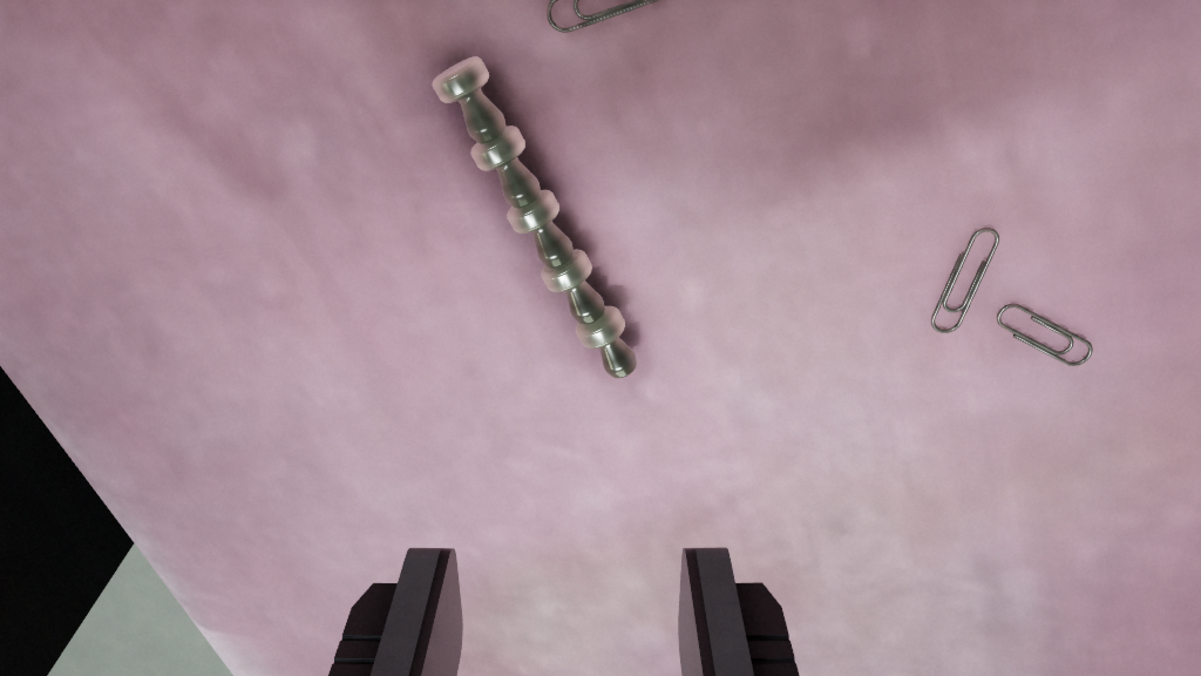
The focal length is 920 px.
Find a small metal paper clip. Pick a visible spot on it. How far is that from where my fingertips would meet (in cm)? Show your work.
Where the fingertips would meet: at (568, 616), depth ≈ 14.2 cm
Small metal paper clip: at (955, 275), depth ≈ 21.7 cm
Ahead = object depth - fingertip depth = 21.7 - 14.2 = 7.5 cm
Right of the fingertips ≈ 8.9 cm
Down from the fingertips ≈ -5.8 cm
Straight-line distance = √(ahead² + right² + down²) = √(7.5² + 8.9² + (-5.8)²) = 13.0 cm
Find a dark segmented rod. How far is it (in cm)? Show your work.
Location: (534, 207)
Edge pixels: (453, 65), (625, 376)
Size in pixels = √((625 - 453)² + (376 - 65)²) = 355 px
Actual size ≈ 8.1 cm
Distance from the camera = focal length · actual size / size in pixels = 920 · 8.1 / 355 = 21.0 cm
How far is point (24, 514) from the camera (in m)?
0.382
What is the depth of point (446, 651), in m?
0.136
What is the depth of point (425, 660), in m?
0.121
